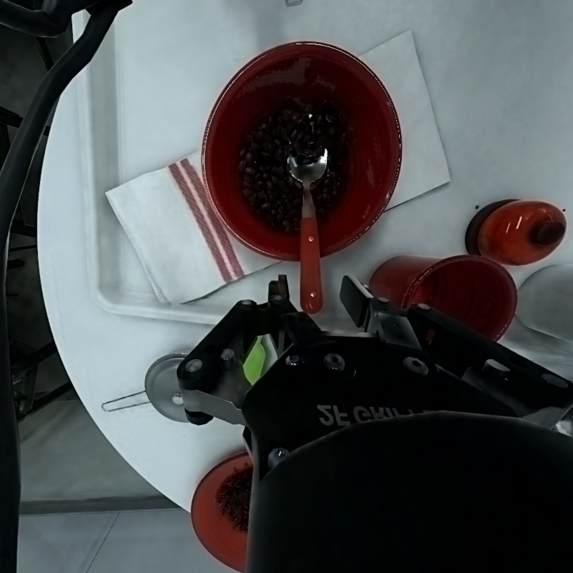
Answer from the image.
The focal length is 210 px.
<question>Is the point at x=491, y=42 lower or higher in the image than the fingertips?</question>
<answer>Higher</answer>
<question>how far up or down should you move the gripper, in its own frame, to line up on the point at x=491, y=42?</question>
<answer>198 mm up</answer>
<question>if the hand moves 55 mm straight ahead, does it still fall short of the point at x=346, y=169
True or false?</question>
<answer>True</answer>
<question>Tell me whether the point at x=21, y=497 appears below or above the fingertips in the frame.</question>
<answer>Below</answer>
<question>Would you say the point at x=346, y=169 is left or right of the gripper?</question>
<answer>Right</answer>
